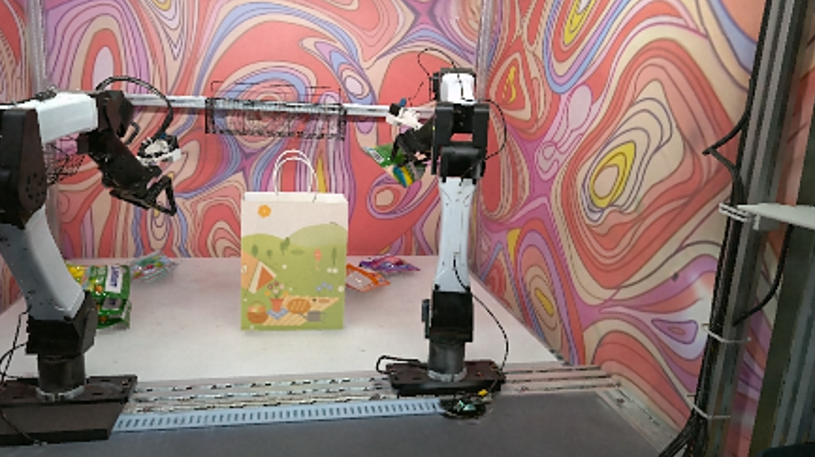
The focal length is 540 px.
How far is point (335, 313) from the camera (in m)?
1.118
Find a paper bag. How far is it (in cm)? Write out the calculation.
Pixel: (307, 267)
Edges: (240, 240), (345, 240)
Size in pixels = 345 - 240 = 105 px
Actual size: about 20.6 cm
Distance = focal length * actual size / size in pixels = 540 * 20.6 / 105 = 105.9 cm
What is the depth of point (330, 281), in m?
1.100
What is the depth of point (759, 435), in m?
0.730
